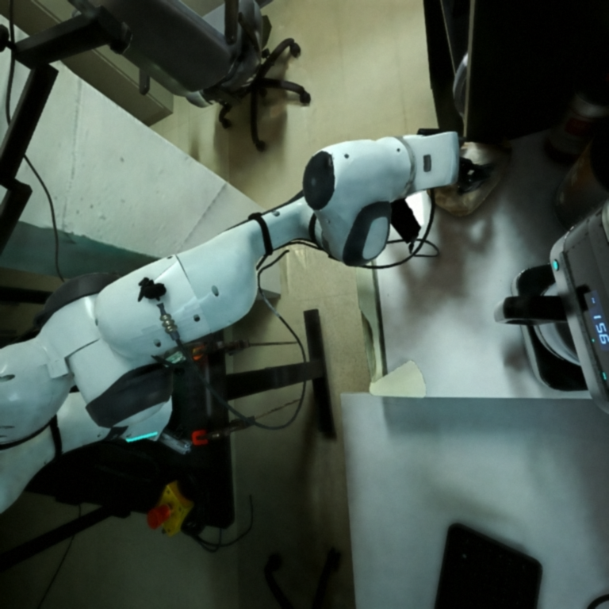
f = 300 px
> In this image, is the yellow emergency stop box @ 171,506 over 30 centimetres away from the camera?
yes
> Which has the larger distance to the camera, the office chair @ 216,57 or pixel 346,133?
pixel 346,133
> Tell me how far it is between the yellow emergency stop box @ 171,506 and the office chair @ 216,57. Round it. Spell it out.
one hundred sixty centimetres
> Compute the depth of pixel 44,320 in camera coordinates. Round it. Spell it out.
thirty-eight centimetres
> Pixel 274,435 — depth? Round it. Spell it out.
one hundred sixty-five centimetres
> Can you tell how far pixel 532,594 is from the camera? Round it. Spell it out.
fifty-six centimetres
